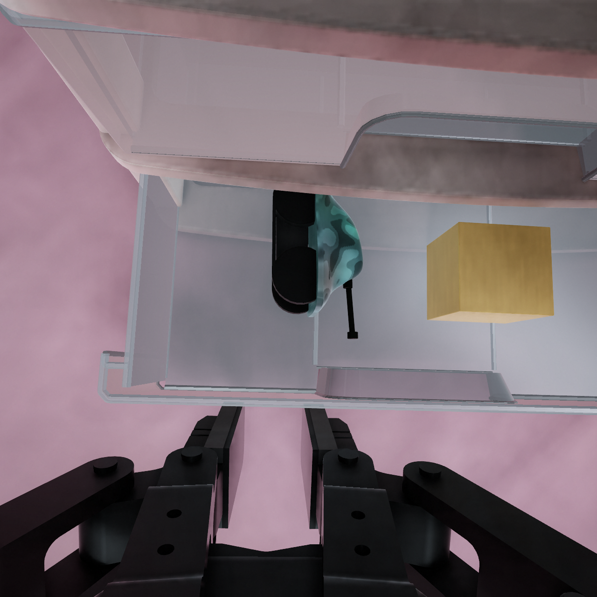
How far apart are the jaw tips and the yellow block?
The straight-line distance between the gripper tips and the yellow block is 88mm.
How far left or right should I steer the arm to line up with the spot at (x=440, y=259)?
With respect to the gripper tips, the lateral displacement of the spot at (x=440, y=259) is 66mm right.
how much to nudge the hand left or right for the spot at (x=357, y=236)
To line the gripper up with the spot at (x=357, y=236), it needs to move 31mm right.
Is the spot at (x=440, y=259) still farther away than 60mm along the line the tool tip is pointing?
no
Across and up/down, how far is the spot at (x=274, y=213) from where the TCP is pointing?
Pointing the fingers straight at the spot at (x=274, y=213) calls for a shift of 1mm right and 74mm up.
Forward distance along the tool axis, fingertips to the spot at (x=274, y=213)?
The along-axis distance from the fingertips to the spot at (x=274, y=213) works out to 21mm.
What forward distance along the gripper's pointing direction separates the fingertips from the spot at (x=357, y=236)?
Looking down the gripper's axis, the fingertips are behind the spot at (x=357, y=236) by 27mm.
